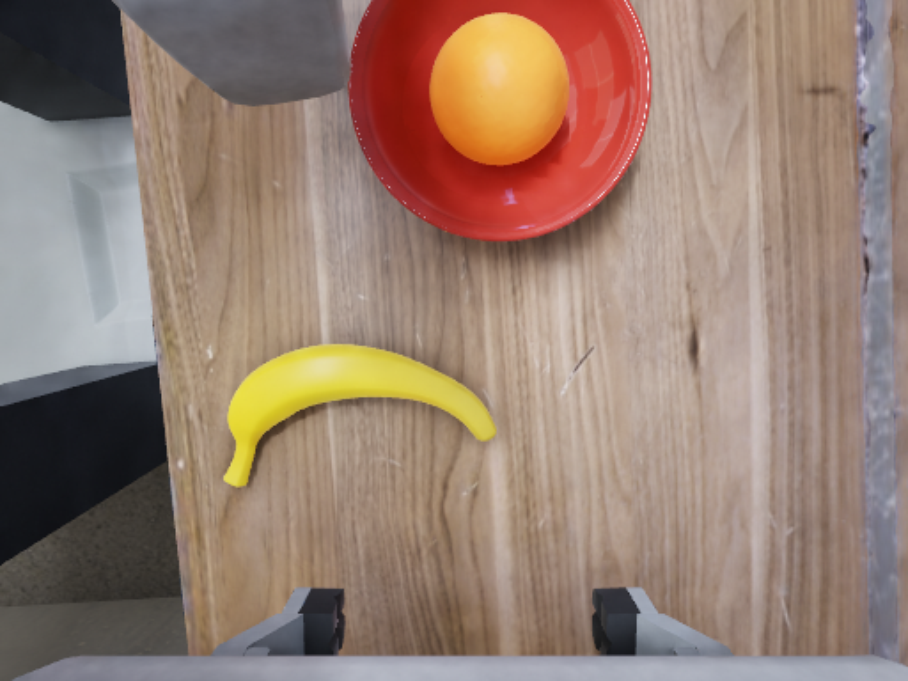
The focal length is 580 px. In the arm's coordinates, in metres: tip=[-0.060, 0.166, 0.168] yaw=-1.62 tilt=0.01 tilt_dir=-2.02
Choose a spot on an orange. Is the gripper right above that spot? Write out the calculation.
Orange: at (509, 82)
Spot straight below the gripper: (456, 436)
Error right in the image ≈ 0.024 m
Error up in the image ≈ 0.201 m
Image right, in the arm's axes = (cos(yaw), sin(yaw)) = (cos(-1.62), sin(-1.62)) = (-0.049, -0.999)
Image up, in the arm's axes = (-sin(yaw), cos(yaw)) = (0.999, -0.049)
Move = error right · image right + error up · image up = 0.024 · (-0.049, -0.999) + 0.201 · (0.999, -0.049) = (0.200, -0.034) m
New position = tip + move = (-0.060, 0.166) + (0.200, -0.034) = (0.140, 0.132) m
Distance to move = √(0.200² + (-0.034)²) = 0.203 m
Lined up (within 0.02 m)? 0.203 ≥ 0.02, so no
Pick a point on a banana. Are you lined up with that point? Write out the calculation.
Banana: at (250, 417)
Spot straight below the gripper: (456, 436)
Error right in the image ≈ -0.125 m
Error up in the image ≈ 0.020 m
Image right, in the arm's axes = (cos(yaw), sin(yaw)) = (cos(-1.62), sin(-1.62)) = (-0.049, -0.999)
Image up, in the arm's axes = (-sin(yaw), cos(yaw)) = (0.999, -0.049)
Move = error right · image right + error up · image up = -0.125 · (-0.049, -0.999) + 0.020 · (0.999, -0.049) = (0.026, 0.124) m
New position = tip + move = (-0.060, 0.166) + (0.026, 0.124) = (-0.034, 0.290) m
Distance to move = √(0.026² + 0.124²) = 0.127 m
Lined up (within 0.02 m)? 0.127 ≥ 0.02, so no
